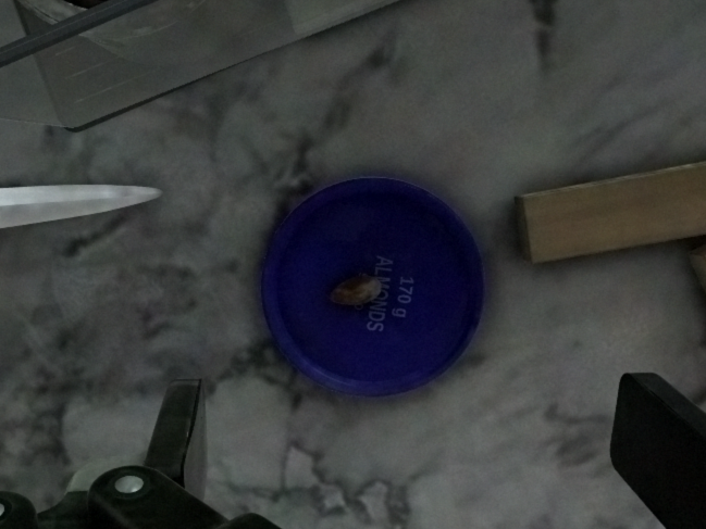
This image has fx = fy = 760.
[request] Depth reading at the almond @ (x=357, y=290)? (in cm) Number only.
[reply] 29.2
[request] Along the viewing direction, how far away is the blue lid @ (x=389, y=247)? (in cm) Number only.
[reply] 29.8
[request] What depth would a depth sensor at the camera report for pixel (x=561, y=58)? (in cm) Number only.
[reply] 29.4
